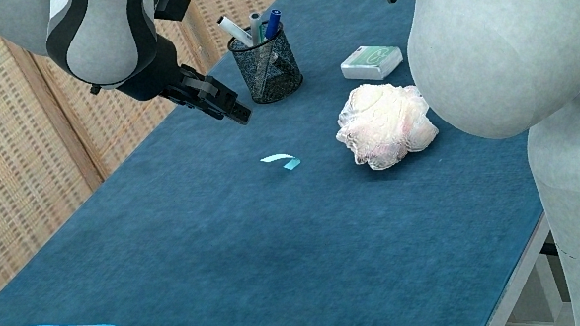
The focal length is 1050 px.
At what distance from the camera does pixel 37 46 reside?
1037 mm

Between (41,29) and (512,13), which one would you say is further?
(41,29)

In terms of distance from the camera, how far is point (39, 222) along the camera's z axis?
1.902 meters

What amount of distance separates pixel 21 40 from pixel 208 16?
1347 millimetres

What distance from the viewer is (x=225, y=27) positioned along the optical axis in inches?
61.26

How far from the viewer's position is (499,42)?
0.610 m

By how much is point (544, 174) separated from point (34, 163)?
4.315ft

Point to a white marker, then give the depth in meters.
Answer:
(241, 38), 1.564 meters

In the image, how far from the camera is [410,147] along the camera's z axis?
126.6 cm

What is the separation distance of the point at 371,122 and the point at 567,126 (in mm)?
526

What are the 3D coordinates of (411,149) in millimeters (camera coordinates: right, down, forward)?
(146, -16, 1269)

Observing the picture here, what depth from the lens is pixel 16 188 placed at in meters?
1.862

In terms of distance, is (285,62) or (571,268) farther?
(285,62)

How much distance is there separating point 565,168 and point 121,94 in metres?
1.493

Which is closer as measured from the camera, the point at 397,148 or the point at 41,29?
the point at 41,29

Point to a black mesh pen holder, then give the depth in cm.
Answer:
(278, 84), 160.5 cm

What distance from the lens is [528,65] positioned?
2.007ft

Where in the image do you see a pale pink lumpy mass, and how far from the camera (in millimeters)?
(366, 114), 1262 millimeters

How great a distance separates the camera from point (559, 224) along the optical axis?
2.509 ft

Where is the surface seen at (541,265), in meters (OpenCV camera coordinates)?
(0.456, 0.185, 1.924)
